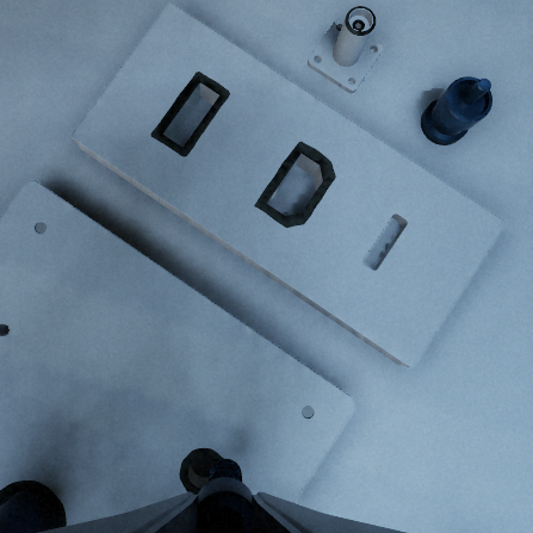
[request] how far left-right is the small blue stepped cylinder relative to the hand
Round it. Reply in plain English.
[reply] 6 centimetres right to line up with the small blue stepped cylinder.
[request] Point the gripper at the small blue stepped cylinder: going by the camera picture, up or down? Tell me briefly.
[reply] Up.
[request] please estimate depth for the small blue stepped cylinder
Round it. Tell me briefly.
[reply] Somewhere near 12 centimetres.
